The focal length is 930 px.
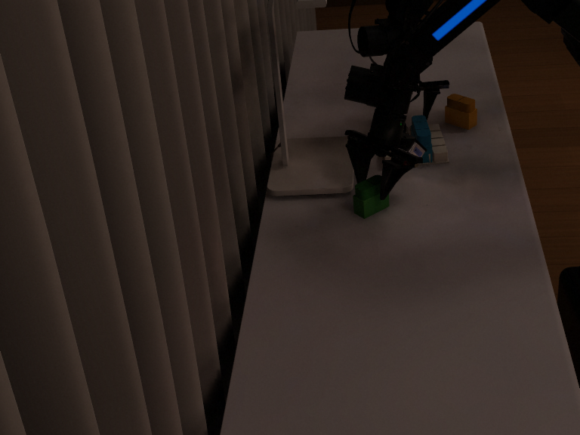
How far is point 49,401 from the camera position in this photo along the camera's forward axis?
2.656 feet

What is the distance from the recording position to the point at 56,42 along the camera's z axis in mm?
794

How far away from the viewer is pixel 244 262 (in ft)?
5.975

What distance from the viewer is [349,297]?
1.488 metres

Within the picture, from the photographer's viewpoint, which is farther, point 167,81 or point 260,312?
point 260,312

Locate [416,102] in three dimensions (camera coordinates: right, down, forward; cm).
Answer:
(28.1, -25.6, 206.7)

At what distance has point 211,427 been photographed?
1484 millimetres

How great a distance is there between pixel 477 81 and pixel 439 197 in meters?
0.514

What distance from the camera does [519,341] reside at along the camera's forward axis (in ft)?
4.474

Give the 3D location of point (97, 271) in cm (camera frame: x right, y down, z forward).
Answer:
(-18.9, 5.3, 91.0)

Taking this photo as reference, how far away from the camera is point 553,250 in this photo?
2.829 m

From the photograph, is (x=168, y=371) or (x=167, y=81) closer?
(x=168, y=371)

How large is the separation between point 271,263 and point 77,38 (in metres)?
0.756

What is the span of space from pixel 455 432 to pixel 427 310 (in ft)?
0.850

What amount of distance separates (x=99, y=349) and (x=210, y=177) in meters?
0.528

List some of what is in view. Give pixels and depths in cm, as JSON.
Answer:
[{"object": "white lamp stand", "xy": [295, 158], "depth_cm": 185.5}, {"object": "yellow block", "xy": [456, 109], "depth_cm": 193.5}]

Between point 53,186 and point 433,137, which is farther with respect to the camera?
point 433,137

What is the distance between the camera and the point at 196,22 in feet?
4.637
